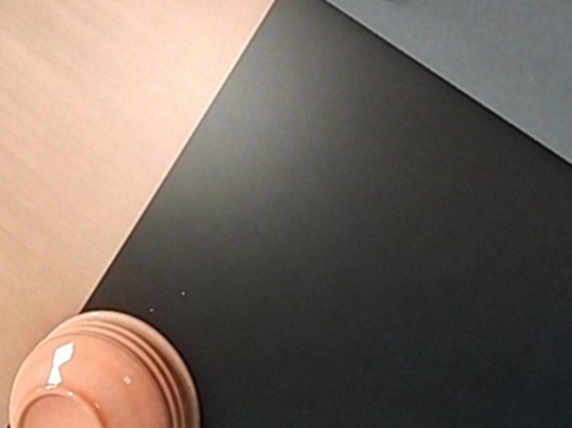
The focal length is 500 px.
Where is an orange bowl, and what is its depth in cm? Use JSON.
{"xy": [62, 423], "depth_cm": 22.7}
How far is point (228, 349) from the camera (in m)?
0.244
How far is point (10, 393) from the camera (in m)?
0.290
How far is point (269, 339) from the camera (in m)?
0.237
